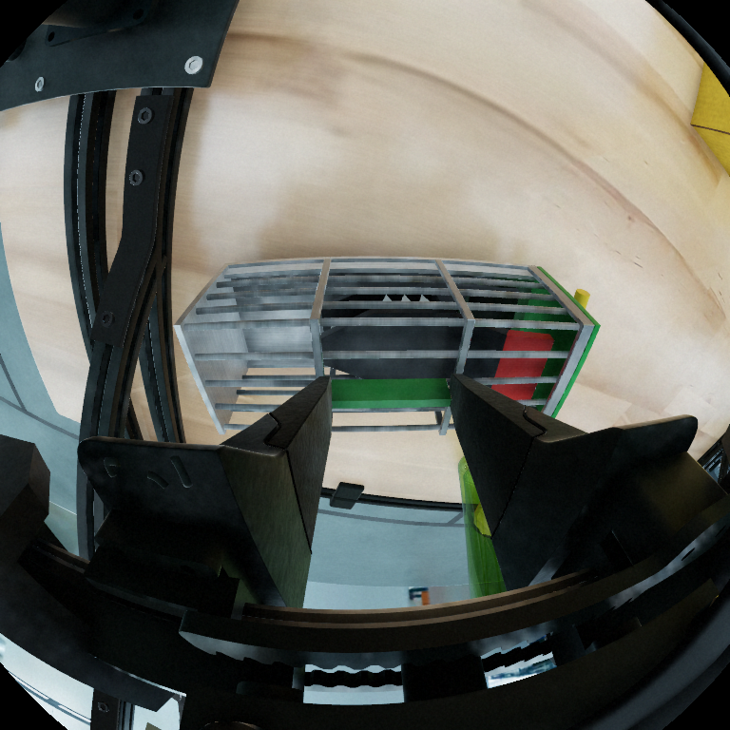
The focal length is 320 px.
> quick check: the spot at (556, 106) or the spot at (84, 385) closer to cam? Tell me briefly.
Should be the spot at (556, 106).
> Give me the depth of the cage at (269, 295). Report lengths in centimetres. Tell me briefly.
11.6 centimetres from the camera.
> Say the depth of the spot at (95, 422). Report lengths in centimetres. Tell me briefly.
About 12.7 centimetres from the camera.
